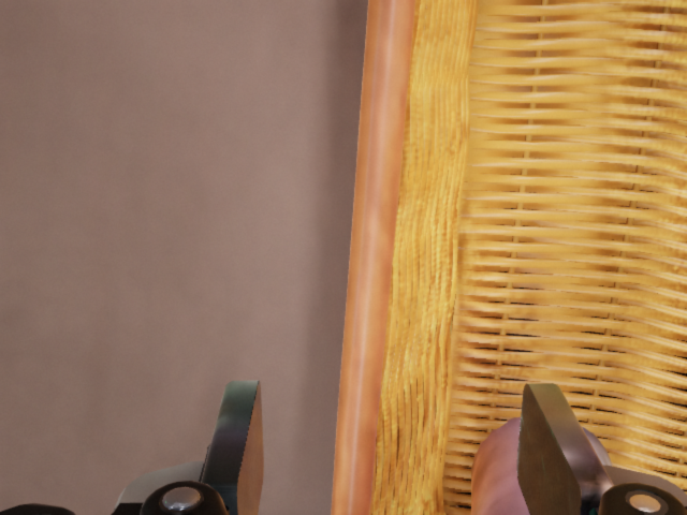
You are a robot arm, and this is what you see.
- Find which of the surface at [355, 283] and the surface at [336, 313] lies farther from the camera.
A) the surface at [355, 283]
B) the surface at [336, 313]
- B) the surface at [336, 313]
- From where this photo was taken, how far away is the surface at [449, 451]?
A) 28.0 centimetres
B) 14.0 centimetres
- A) 28.0 centimetres
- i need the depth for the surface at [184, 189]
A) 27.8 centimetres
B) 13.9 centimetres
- A) 27.8 centimetres
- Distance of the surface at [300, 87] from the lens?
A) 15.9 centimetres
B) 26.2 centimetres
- B) 26.2 centimetres
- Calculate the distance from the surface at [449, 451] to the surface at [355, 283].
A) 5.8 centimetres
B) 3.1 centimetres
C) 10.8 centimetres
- C) 10.8 centimetres
